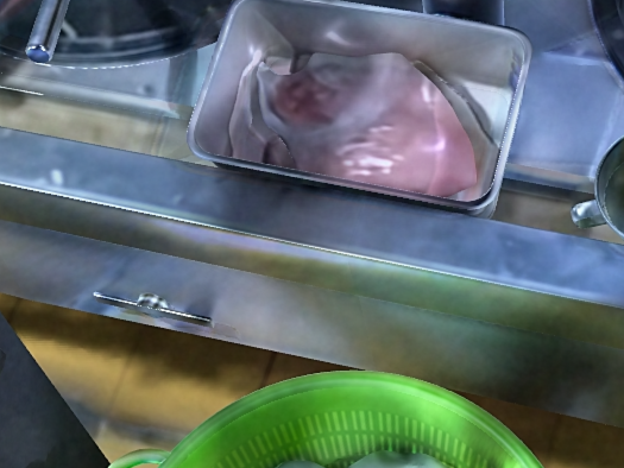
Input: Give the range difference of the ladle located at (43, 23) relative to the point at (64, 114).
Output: -0.180 meters
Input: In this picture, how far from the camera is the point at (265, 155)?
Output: 1.222 meters
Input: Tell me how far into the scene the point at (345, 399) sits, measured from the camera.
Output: 1.130 meters
